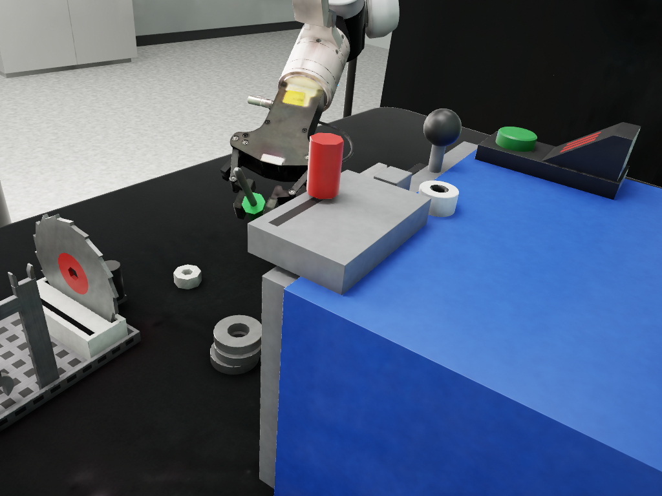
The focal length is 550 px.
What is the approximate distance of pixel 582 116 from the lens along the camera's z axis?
1.02m

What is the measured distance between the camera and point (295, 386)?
0.23m

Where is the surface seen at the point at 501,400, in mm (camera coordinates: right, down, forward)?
(54, 49, 174)

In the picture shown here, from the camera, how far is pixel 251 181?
0.48 metres

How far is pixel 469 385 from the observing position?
17.9 centimetres

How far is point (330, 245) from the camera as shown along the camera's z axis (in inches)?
8.44

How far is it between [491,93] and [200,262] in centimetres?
85.1

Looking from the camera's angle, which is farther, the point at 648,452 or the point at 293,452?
the point at 293,452

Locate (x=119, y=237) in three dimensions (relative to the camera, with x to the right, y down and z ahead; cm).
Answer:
(-21.0, -1.1, 54.2)

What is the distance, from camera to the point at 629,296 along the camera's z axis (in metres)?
0.23

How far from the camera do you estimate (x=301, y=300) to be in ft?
0.68

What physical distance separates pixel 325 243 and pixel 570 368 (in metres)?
0.10

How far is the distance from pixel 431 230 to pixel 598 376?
103 mm

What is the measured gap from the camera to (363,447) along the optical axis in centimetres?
22.2

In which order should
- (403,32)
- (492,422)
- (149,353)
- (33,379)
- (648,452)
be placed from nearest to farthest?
(648,452) → (492,422) → (33,379) → (149,353) → (403,32)

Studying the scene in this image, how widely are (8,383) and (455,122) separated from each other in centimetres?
31.8

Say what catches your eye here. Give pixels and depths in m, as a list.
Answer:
- ring (231, 343): 0.388 m
- large blade (57, 233): 0.390 m
- spacer (181, 278): 0.473 m
- rod (255, 202): 0.459 m

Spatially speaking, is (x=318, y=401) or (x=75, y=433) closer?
(x=318, y=401)
